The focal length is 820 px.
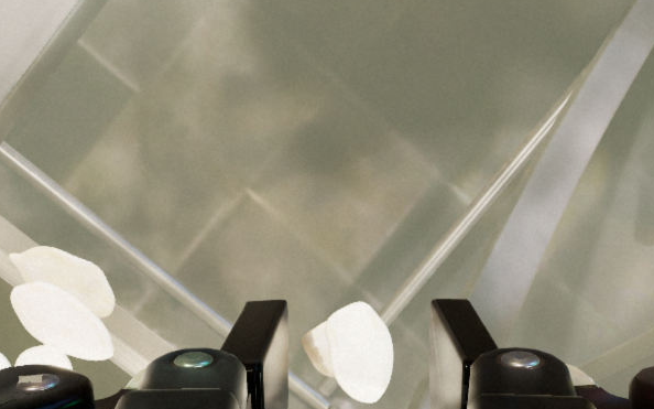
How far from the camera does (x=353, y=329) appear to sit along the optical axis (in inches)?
6.01

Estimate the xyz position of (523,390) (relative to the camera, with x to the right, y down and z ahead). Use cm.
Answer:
(2.2, 2.1, 9.2)

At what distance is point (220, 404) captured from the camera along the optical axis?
0.248ft

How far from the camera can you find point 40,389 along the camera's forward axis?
9.7cm

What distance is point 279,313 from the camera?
0.137 m

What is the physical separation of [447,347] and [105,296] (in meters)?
0.069

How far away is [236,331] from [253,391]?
18mm

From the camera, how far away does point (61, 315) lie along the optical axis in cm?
15.7

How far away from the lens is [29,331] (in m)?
0.159

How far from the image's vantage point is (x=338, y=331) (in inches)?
6.00

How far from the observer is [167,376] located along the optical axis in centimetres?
9.7

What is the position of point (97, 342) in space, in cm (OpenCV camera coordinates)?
(-4.4, 2.6, 15.9)

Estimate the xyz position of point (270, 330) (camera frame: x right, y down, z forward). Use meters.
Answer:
(-0.009, 0.019, 0.128)

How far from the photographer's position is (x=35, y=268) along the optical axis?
15.7cm
